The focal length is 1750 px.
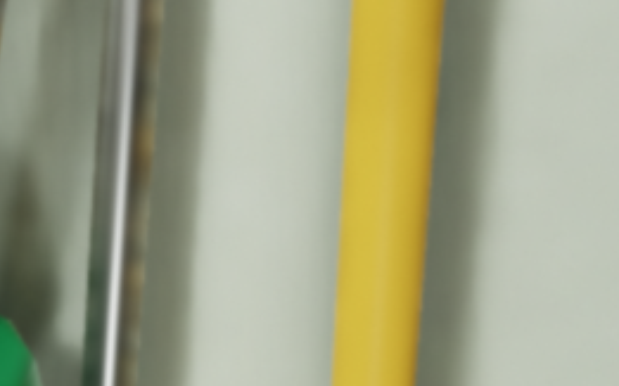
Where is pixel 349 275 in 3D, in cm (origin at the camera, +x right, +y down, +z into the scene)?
(0.3, 0.6, 12.8)

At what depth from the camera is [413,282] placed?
129mm

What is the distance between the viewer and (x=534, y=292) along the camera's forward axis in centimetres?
14.7

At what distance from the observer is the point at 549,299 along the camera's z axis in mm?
148

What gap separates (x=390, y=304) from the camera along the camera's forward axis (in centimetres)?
12.8

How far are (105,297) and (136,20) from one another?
2.2cm

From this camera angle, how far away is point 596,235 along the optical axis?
146 mm

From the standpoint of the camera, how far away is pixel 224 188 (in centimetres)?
13.7

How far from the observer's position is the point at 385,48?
0.390 ft

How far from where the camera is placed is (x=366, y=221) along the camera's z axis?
0.412 feet

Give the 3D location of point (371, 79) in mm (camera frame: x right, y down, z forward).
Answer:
(4, -8, 120)

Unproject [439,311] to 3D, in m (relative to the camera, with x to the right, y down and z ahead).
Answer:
(0.011, 0.010, 0.146)

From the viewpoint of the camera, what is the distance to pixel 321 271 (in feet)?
0.467
